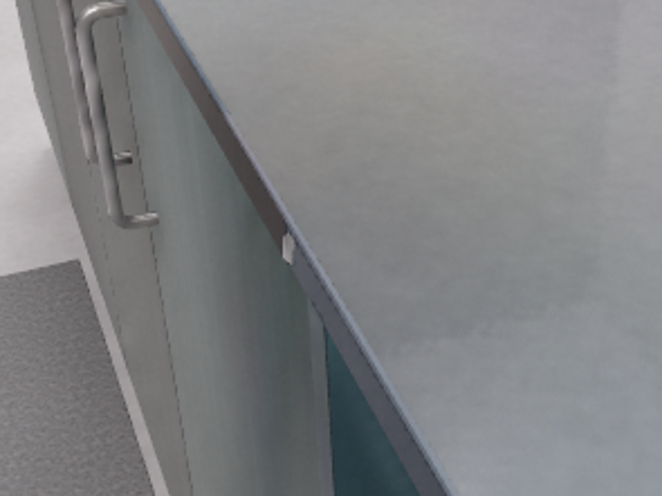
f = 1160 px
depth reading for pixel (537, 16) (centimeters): 49.8
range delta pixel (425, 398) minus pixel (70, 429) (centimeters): -125.3
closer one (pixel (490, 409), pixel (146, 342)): pixel (490, 409)
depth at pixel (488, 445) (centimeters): 28.6
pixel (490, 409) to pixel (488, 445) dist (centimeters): 1.3
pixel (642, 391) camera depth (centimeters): 30.0
